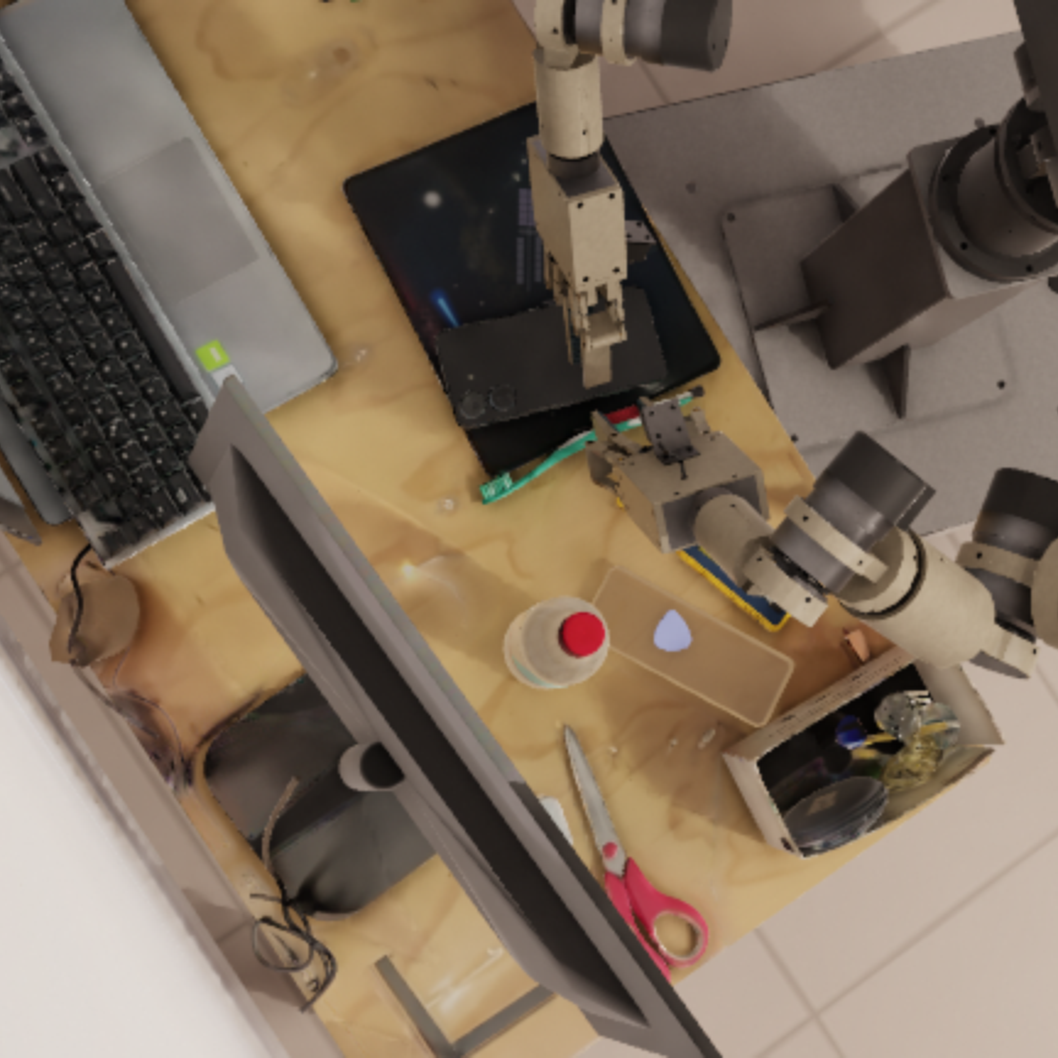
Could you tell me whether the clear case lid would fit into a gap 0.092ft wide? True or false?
false
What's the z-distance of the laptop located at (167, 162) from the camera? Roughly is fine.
roughly 6ft
